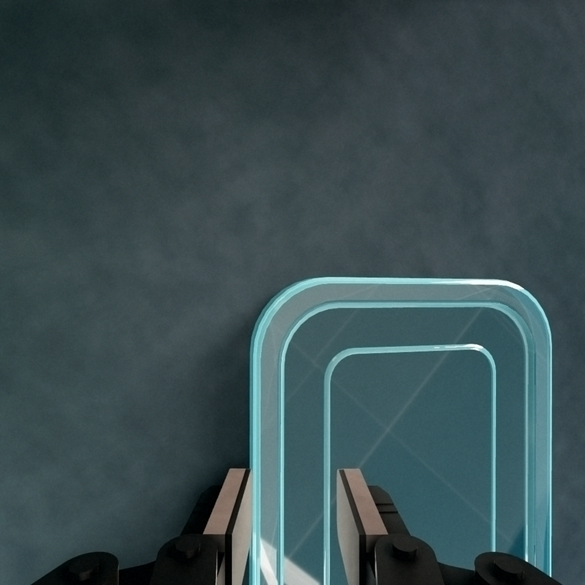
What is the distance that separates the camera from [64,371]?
12.0cm

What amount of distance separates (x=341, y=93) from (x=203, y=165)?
0.057m

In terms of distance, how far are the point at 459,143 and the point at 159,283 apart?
0.410 ft

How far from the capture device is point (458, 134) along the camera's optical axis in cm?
15.4

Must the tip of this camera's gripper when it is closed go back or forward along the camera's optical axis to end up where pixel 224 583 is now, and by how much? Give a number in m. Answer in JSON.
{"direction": "back", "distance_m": 0.031}

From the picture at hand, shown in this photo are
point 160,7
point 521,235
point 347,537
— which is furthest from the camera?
point 521,235

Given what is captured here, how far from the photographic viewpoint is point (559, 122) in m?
0.166

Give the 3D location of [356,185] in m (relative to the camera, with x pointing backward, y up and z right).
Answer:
(-0.143, 0.039, 0.023)

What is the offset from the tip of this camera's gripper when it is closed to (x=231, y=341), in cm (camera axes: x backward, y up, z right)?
(-1.4, 4.9, -2.1)

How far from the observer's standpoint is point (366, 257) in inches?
5.68

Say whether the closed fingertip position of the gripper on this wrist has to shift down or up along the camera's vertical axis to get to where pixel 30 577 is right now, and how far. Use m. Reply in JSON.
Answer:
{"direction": "down", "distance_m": 0.020}

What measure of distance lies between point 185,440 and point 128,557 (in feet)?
0.130

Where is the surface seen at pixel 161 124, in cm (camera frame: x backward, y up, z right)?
(-12.7, 5.4, -4.2)

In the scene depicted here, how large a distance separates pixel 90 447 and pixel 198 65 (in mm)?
127

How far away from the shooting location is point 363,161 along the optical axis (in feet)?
0.473

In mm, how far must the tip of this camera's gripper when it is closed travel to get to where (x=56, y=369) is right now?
84

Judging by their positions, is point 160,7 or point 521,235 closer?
point 160,7

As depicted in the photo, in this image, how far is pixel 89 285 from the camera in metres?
0.122

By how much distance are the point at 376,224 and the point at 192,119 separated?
73 mm

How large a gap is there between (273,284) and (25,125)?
3.50 inches

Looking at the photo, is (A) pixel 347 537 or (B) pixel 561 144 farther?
(B) pixel 561 144

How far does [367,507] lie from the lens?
0.099 metres

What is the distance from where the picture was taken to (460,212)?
0.154m

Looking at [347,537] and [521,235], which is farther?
[521,235]

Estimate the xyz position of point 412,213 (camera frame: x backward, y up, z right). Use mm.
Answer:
(-149, 30, 45)

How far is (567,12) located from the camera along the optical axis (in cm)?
16.7

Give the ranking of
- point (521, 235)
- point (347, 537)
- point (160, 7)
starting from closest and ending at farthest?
point (347, 537)
point (160, 7)
point (521, 235)
